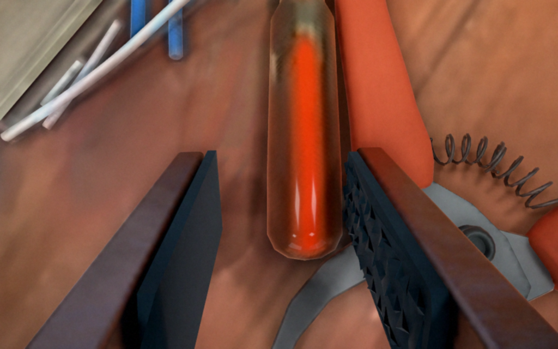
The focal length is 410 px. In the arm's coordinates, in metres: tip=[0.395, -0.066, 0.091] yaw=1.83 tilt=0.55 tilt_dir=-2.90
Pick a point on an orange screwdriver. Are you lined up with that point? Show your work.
Orange screwdriver: pixel (294, 112)
Going straight down, the gripper lands at: (280, 195)
Error right in the picture ≈ 0.004 m
Error up in the picture ≈ 0.018 m
Picture right, in the arm's axes = (cos(yaw), sin(yaw)) = (cos(1.83), sin(1.83)) = (-0.256, 0.967)
Picture up, in the arm's axes = (-sin(yaw), cos(yaw)) = (-0.967, -0.256)
Move = error right · picture right + error up · picture up = 0.004 · (-0.256, 0.967) + 0.018 · (-0.967, -0.256) = (-0.018, -0.001) m
Target = tip + move = (0.395, -0.066) + (-0.018, -0.001) = (0.377, -0.067) m
Distance to move = √((-0.018)² + (-0.001)²) = 0.018 m
Lined up (within 0.02 m)? 0.018 < 0.02, so yes
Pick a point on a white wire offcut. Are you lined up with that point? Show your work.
White wire offcut: pixel (77, 66)
Going straight down, the gripper lands at: (280, 195)
Error right in the picture ≈ -0.055 m
Error up in the picture ≈ 0.038 m
Picture right, in the arm's axes = (cos(yaw), sin(yaw)) = (cos(1.83), sin(1.83)) = (-0.256, 0.967)
Picture up, in the arm's axes = (-sin(yaw), cos(yaw)) = (-0.967, -0.256)
Move = error right · picture right + error up · picture up = -0.055 · (-0.256, 0.967) + 0.038 · (-0.967, -0.256) = (-0.023, -0.063) m
Target = tip + move = (0.395, -0.066) + (-0.023, -0.063) = (0.372, -0.129) m
Distance to move = √((-0.023)² + (-0.063)²) = 0.067 m
Lined up (within 0.02 m)? 0.067 ≥ 0.02, so no
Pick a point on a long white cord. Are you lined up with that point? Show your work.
Long white cord: pixel (156, 25)
Going straight down, the gripper lands at: (280, 195)
Error right in the picture ≈ -0.030 m
Error up in the picture ≈ 0.043 m
Picture right, in the arm's axes = (cos(yaw), sin(yaw)) = (cos(1.83), sin(1.83)) = (-0.256, 0.967)
Picture up, in the arm's axes = (-sin(yaw), cos(yaw)) = (-0.967, -0.256)
Move = error right · picture right + error up · picture up = -0.030 · (-0.256, 0.967) + 0.043 · (-0.967, -0.256) = (-0.034, -0.040) m
Target = tip + move = (0.395, -0.066) + (-0.034, -0.040) = (0.361, -0.106) m
Distance to move = √((-0.034)² + (-0.040)²) = 0.052 m
Lined up (within 0.02 m)? 0.052 ≥ 0.02, so no
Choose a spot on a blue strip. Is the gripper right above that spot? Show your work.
Blue strip: pixel (176, 54)
Going straight down, the gripper lands at: (280, 195)
Error right in the picture ≈ -0.028 m
Error up in the picture ≈ 0.040 m
Picture right, in the arm's axes = (cos(yaw), sin(yaw)) = (cos(1.83), sin(1.83)) = (-0.256, 0.967)
Picture up, in the arm's axes = (-sin(yaw), cos(yaw)) = (-0.967, -0.256)
Move = error right · picture right + error up · picture up = -0.028 · (-0.256, 0.967) + 0.040 · (-0.967, -0.256) = (-0.032, -0.037) m
Target = tip + move = (0.395, -0.066) + (-0.032, -0.037) = (0.363, -0.103) m
Distance to move = √((-0.032)² + (-0.037)²) = 0.049 m
Lined up (within 0.02 m)? 0.049 ≥ 0.02, so no
